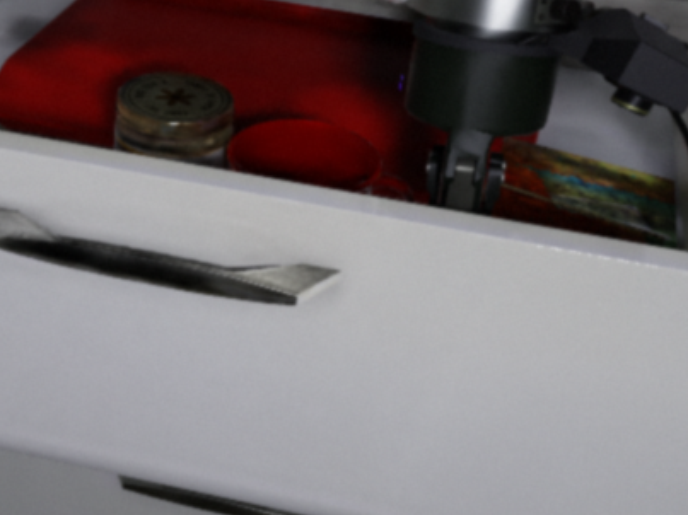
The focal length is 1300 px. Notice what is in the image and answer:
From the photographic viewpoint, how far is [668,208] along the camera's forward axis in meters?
0.925

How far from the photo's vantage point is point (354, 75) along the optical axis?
1.034m

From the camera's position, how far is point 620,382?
628 millimetres

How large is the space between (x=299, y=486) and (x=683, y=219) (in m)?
0.367

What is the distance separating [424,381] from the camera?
2.120 feet

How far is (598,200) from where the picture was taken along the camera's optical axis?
2.998ft

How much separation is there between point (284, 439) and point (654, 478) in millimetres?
185

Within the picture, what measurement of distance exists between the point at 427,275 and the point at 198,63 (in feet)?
1.518

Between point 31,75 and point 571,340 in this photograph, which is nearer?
point 571,340

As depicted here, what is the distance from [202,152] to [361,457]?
213 mm

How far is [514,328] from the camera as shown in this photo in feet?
2.039

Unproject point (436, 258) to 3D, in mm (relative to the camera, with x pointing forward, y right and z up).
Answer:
(608, 42, 0)

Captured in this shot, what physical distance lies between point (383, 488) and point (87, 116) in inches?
15.12

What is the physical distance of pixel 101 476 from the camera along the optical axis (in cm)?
106.6

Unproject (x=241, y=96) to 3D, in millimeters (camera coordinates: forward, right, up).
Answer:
(981, -77, 121)

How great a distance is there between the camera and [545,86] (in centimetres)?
67.1

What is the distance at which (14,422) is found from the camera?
0.707 metres

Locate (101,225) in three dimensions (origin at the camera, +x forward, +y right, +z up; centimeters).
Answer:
(62.9, -11.8, 1.6)

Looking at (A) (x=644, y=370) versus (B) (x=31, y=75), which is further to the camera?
(B) (x=31, y=75)

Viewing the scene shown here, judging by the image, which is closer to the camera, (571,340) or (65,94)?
(571,340)

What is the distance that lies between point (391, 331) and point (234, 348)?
81mm
